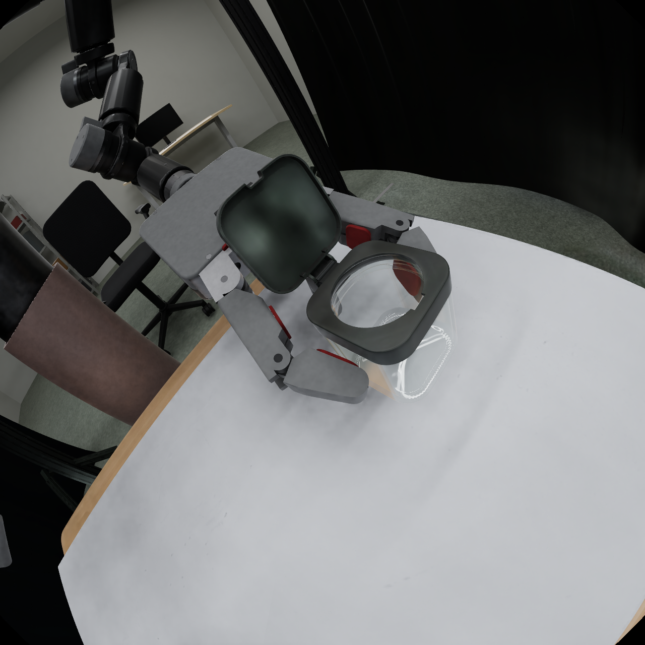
- Please tell me the depth of the clear jar at pixel x=380, y=322 as seen from the camera. I need it in millimeters.
- about 249 millimetres
- How far is the chair at pixel x=101, y=227 from me, looking through this camera (millimeters)?
- about 1362 millimetres
- How much distance separates the camera from point x=330, y=402 (millimeters)?
- about 252 millimetres
- Between point x=374, y=121 and point x=495, y=83, which is nearer the lens?
- point x=495, y=83
- Is distance camera to point x=202, y=570 smaller than 100 millimetres?
- no
- Need depth of point x=549, y=153 from the camera. I need it in millimeters.
- about 936 millimetres
